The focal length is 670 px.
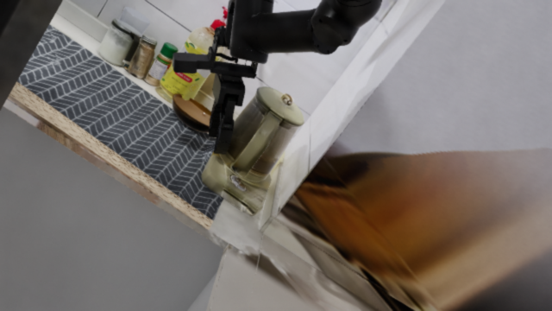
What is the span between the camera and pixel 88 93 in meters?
1.43

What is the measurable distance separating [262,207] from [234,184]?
8.1 centimetres

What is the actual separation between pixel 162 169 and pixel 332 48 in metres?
0.42

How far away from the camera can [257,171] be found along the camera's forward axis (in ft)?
4.86

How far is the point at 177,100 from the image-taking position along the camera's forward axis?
1.66 m

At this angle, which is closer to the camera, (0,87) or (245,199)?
(0,87)

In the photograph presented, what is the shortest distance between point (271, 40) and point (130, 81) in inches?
20.24

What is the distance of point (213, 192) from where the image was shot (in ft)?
4.62

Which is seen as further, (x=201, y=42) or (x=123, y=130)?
(x=201, y=42)

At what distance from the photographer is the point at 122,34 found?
1630 millimetres

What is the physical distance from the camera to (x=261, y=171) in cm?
149.0

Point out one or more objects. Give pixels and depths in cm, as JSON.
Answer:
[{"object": "grey patterned counter cloth", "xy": [116, 104], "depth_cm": 147.5}, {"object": "glass jar", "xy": [125, 48], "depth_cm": 164.7}, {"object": "pale green kettle", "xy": [269, 108], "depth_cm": 142.7}, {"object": "brown shallow bowl", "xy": [199, 116], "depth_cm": 170.0}]

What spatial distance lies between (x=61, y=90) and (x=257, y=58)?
40.9 cm

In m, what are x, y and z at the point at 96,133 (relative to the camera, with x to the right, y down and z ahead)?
(-0.348, -0.043, 1.305)

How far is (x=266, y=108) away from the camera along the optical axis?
1427mm

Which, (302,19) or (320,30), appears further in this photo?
(302,19)

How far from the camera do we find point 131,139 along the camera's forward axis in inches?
54.24

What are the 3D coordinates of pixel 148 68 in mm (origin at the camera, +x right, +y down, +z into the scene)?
(-318, -217, 1686)
